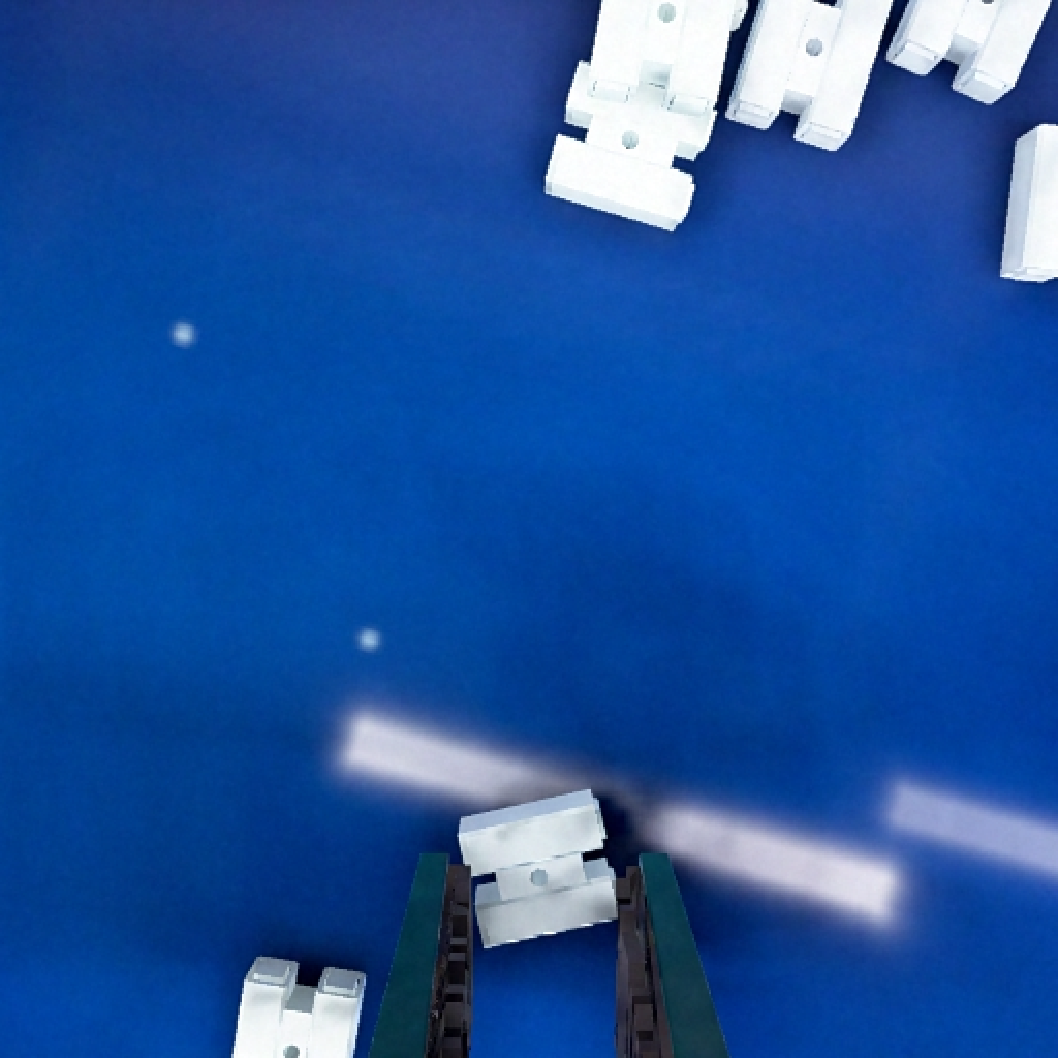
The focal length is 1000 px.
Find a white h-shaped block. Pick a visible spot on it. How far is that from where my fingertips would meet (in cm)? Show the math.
Where the fingertips would meet: at (543, 925), depth ≈ 14.7 cm
White h-shaped block: at (523, 862), depth ≈ 14.4 cm
Forward = object depth − fingertip depth = 14.4 − 14.7 = -0.3 cm
Right of the fingertips ≈ -0.3 cm
Down from the fingertips ≈ -1.0 cm
Total distance = √(forward² + right² + down²) = √((-0.3)² + (-0.3)² + (-1.0)²) = 1.1 cm
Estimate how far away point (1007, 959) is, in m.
0.158
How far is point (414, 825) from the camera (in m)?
0.156
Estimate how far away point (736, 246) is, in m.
0.151
